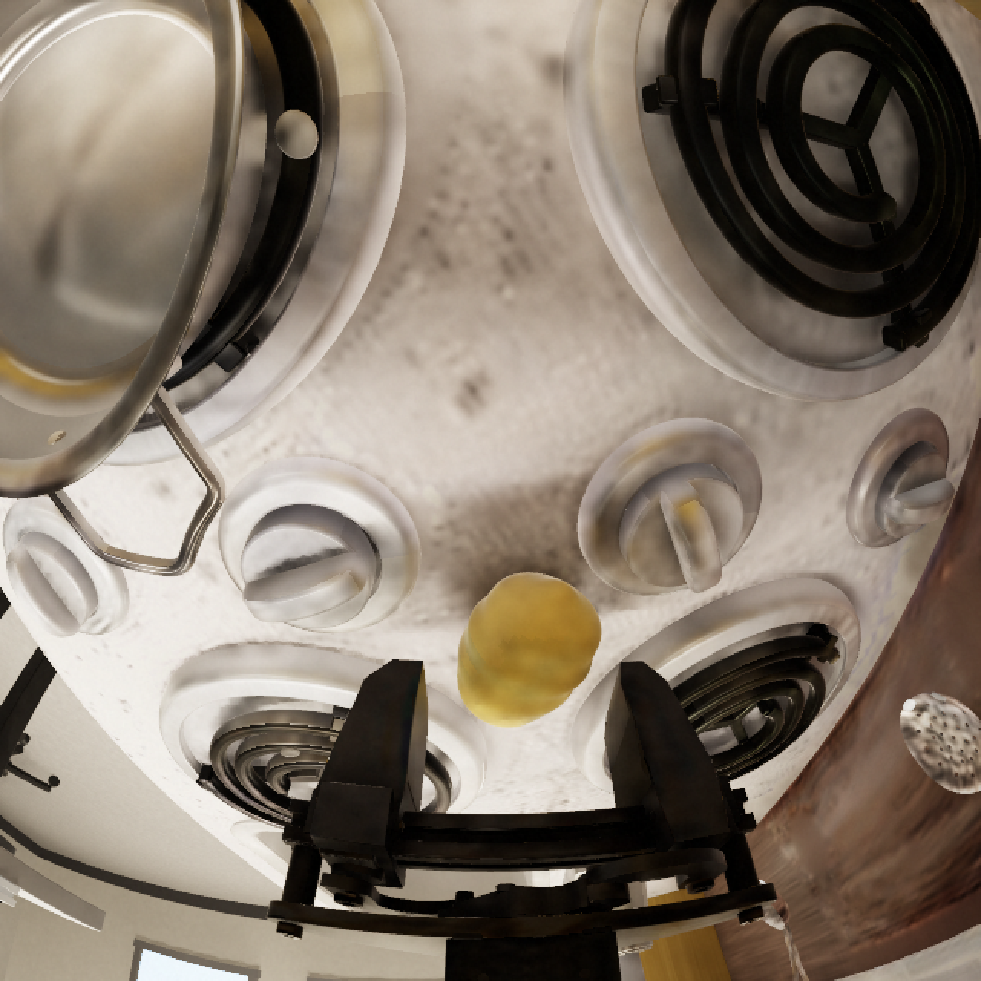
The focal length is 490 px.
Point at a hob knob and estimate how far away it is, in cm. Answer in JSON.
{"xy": [920, 489], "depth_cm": 12.0}
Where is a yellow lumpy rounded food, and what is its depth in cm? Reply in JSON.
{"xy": [529, 621], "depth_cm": 10.8}
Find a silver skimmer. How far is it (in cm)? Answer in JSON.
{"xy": [954, 767], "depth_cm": 9.7}
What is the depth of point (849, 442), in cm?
12.3
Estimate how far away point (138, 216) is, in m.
0.062
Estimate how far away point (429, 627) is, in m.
0.140
